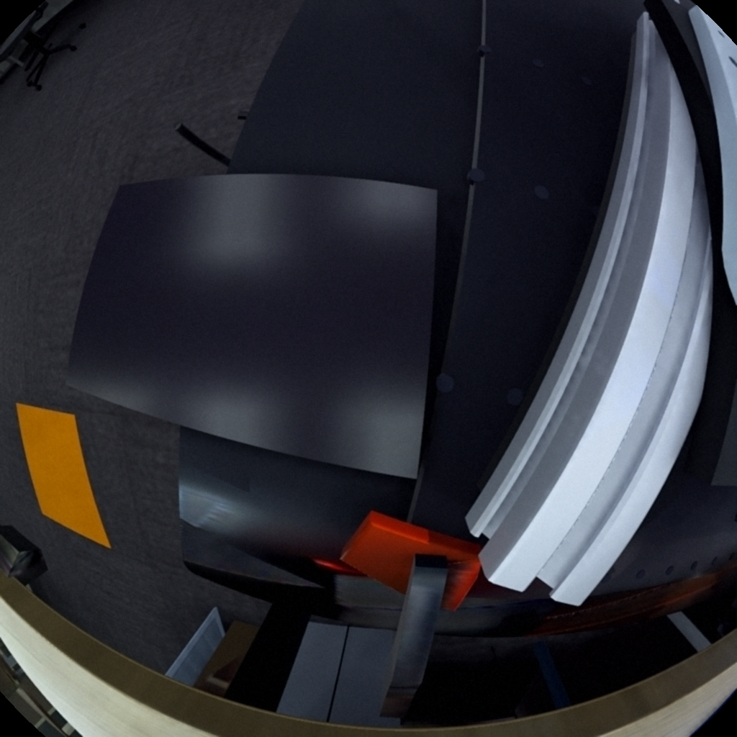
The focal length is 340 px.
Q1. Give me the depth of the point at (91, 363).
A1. Somewhere near 12.3cm.

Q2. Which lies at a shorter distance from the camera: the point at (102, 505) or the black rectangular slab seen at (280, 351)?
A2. Closer: the black rectangular slab seen at (280, 351)

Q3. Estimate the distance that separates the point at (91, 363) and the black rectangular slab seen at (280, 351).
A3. Roughly 10.2cm in a straight line.

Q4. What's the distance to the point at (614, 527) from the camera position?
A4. Roughly 6.7cm from the viewpoint.

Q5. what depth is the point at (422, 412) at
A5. I'd estimate 11.0cm.

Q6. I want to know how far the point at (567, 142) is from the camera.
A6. It's roughly 10.3cm from the lens.

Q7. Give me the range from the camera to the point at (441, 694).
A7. 89.9cm or so.

